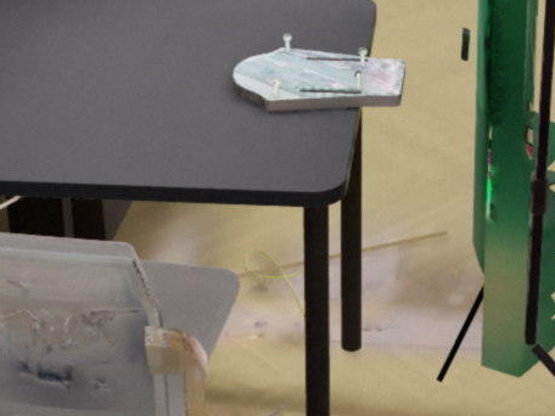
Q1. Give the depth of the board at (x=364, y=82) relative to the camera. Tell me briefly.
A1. 3.66 m, roughly.

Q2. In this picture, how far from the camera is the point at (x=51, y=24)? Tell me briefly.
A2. Looks like 3.92 m.

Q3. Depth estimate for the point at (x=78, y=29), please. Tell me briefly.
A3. Maybe 3.90 m.

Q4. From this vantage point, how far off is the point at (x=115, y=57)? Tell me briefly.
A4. Depth: 3.80 m.

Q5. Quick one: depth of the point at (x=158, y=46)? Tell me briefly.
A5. Somewhere near 3.83 m.

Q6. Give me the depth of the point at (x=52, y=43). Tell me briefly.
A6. That's 3.86 m.

